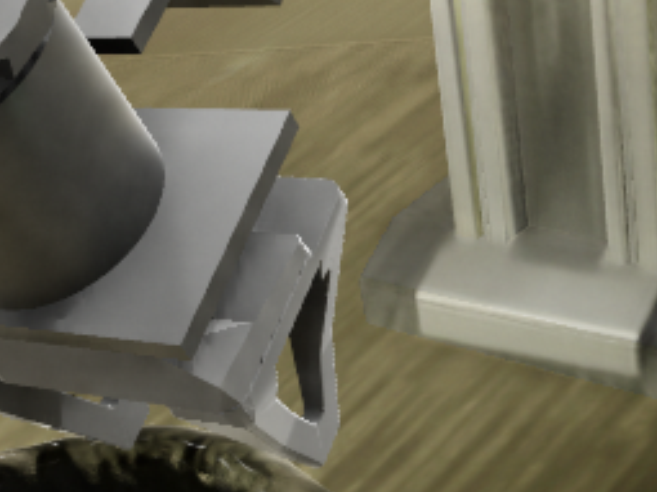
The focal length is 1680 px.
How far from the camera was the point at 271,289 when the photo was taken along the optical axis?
380mm

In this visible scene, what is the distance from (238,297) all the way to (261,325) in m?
0.01

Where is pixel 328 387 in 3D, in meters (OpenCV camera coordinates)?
(0.000, 0.037, 0.437)

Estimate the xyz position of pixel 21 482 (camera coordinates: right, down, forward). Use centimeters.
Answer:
(-15.1, 11.7, 82.2)

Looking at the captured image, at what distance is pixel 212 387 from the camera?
1.195 ft

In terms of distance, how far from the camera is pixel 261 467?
78.4 centimetres

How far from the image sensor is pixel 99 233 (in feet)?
1.20

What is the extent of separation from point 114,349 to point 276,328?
39mm

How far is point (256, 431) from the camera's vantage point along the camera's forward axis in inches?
15.03

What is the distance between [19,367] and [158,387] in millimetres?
38

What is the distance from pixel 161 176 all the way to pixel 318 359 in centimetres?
7.3

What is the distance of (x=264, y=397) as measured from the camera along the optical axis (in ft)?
1.24

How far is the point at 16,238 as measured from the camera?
1.166 ft

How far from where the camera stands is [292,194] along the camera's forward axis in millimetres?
406

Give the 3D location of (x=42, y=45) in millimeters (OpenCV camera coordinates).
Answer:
(-58, -41, 341)

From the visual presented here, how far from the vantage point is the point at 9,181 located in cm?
34.5
